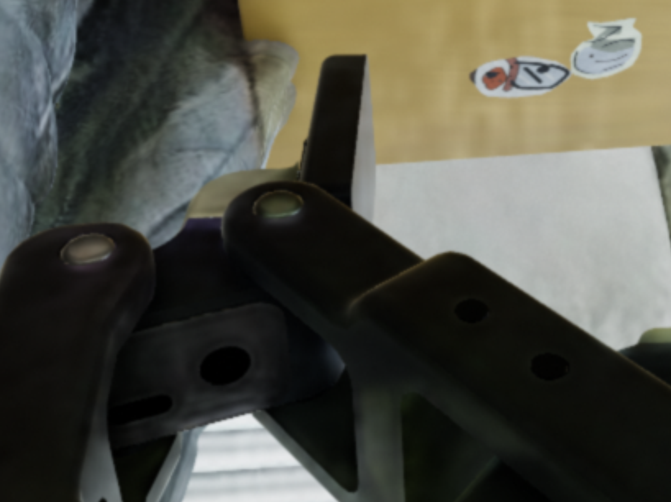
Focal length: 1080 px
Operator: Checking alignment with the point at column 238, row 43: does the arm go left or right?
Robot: Confirmed: left.
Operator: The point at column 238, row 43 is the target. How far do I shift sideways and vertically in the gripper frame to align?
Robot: You'd move 13.6 centimetres to the left and 16.8 centimetres down.
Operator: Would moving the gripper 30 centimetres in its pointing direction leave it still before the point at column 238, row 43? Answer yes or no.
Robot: Yes
